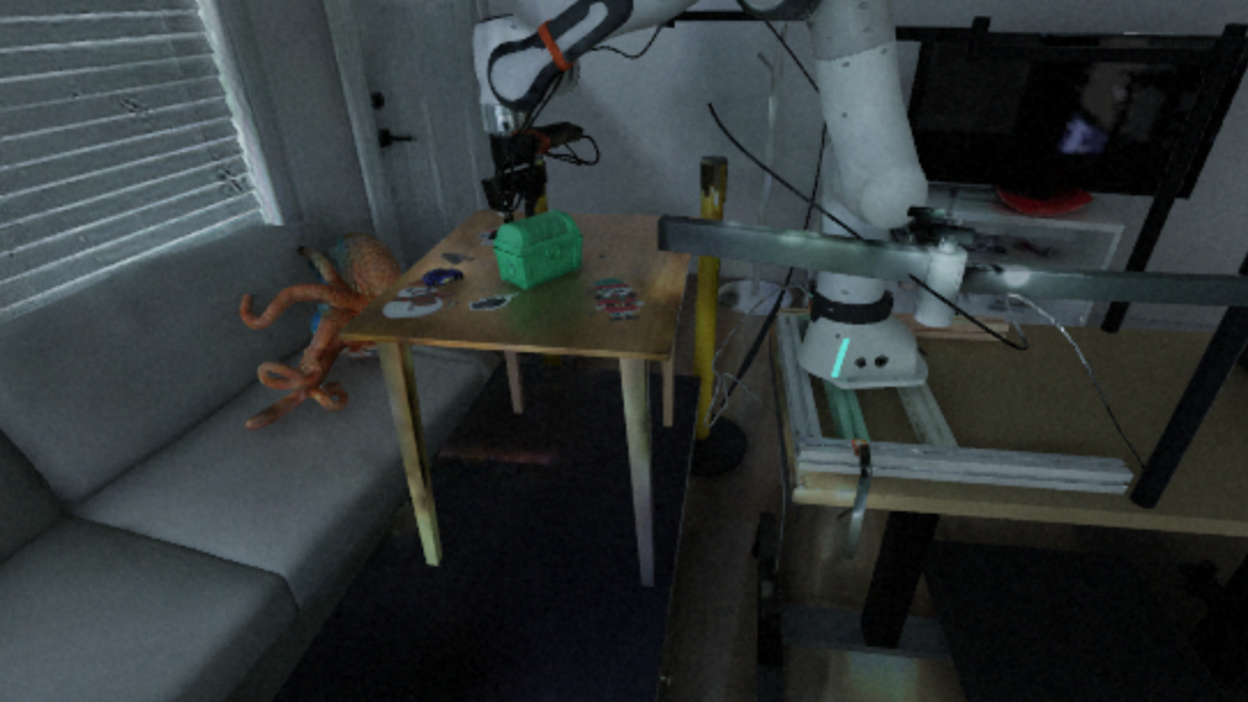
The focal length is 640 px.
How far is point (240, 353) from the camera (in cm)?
173.0
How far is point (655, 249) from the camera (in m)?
1.23
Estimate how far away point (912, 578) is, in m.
1.34
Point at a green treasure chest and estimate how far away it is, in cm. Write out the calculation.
Pixel: (516, 252)
Endpoints: (497, 262), (582, 236)
Size in the image = √((582 - 497)² + (262 - 236)²) = 89 px
Physical size ≈ 15.4 cm
Depth = focal length · physical size / size in the image = 640 · 15.4 / 89 = 110.7 cm
